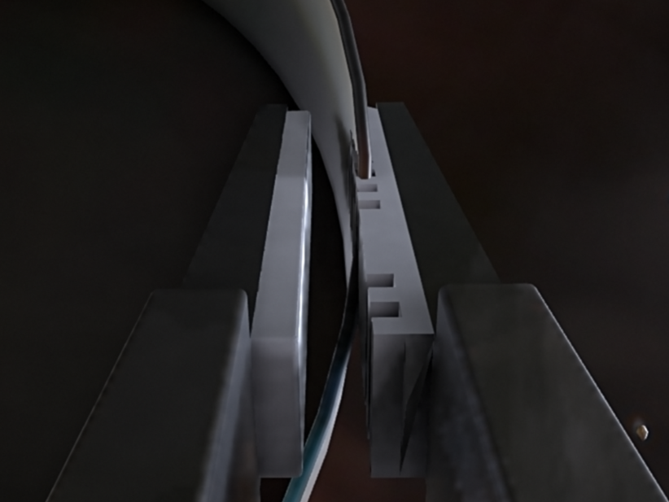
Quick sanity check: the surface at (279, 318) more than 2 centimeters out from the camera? Yes.
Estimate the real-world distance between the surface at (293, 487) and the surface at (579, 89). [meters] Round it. It comes to 0.56 meters.
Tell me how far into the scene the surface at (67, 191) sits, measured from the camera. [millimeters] 123 millimeters, roughly.
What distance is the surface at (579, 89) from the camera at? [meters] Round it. I'd estimate 0.57 meters.
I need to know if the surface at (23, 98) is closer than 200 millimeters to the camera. Yes.
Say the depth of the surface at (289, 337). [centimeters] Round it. The surface at (289, 337) sits about 5 centimeters away.
